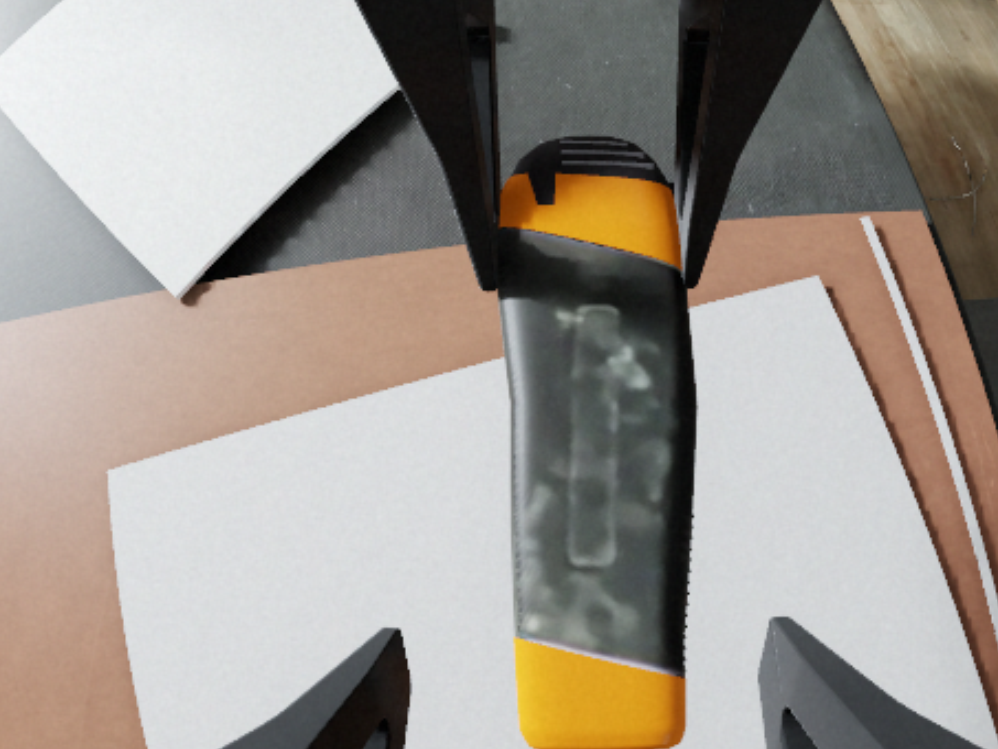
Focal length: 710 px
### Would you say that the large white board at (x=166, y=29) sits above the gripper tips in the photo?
Yep

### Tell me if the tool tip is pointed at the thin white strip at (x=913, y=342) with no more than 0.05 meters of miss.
Nope

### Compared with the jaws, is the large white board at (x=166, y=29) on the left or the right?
Left

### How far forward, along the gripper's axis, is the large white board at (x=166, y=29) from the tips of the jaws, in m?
Roughly 0.299 meters

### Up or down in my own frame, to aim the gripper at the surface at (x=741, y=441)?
Down

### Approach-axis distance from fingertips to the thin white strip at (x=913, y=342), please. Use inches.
Roughly 6.4 inches

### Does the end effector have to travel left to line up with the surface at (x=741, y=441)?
Nope

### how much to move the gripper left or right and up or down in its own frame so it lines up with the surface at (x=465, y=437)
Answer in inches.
Left: 1.6 inches and down: 1.2 inches

